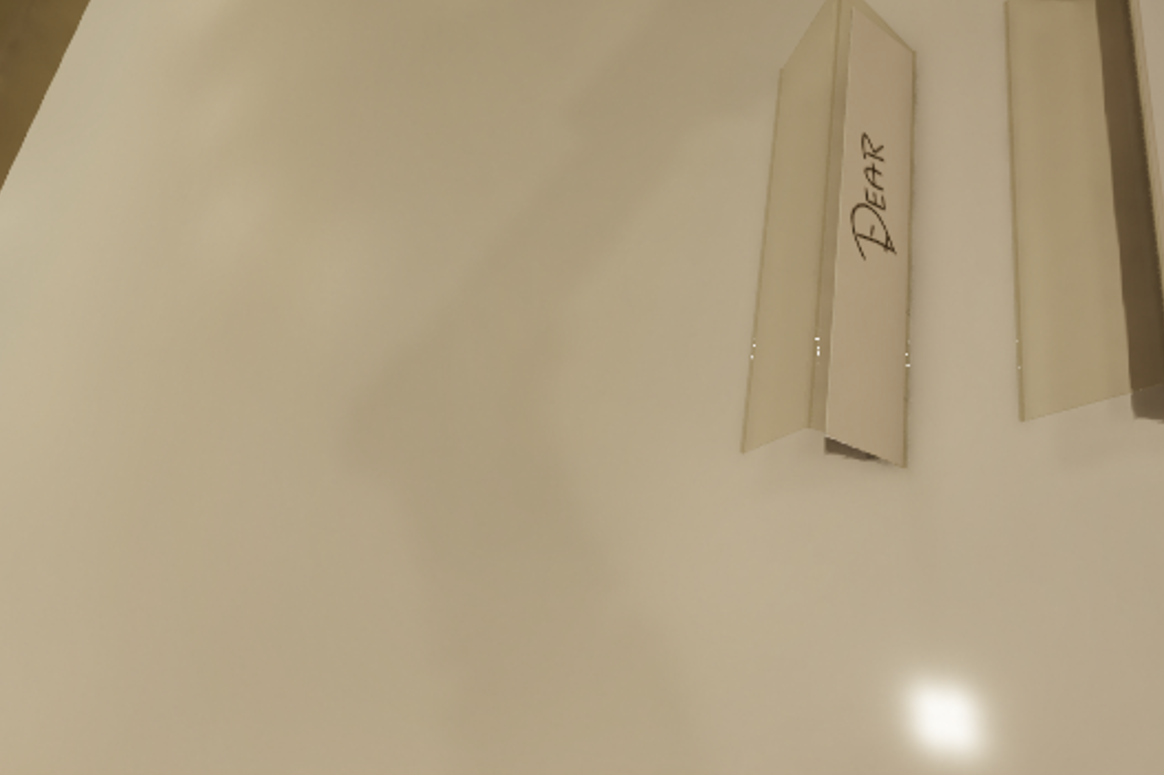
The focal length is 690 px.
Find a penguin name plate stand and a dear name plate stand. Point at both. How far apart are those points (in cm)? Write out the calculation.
Penguin name plate stand: pixel (1123, 202), depth ≈ 22.6 cm
Dear name plate stand: pixel (818, 226), depth ≈ 25.9 cm
Difference in the image plane ≈ 8.8 cm
Depth difference = 25.9 − 22.6 = 3.3 cm
Total distance = √(difference in the image plane² + depth difference²) = √(8.8² + 3.3²) = 9.4 cm
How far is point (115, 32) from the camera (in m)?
0.68
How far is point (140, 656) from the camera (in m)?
0.37
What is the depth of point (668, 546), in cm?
28.2
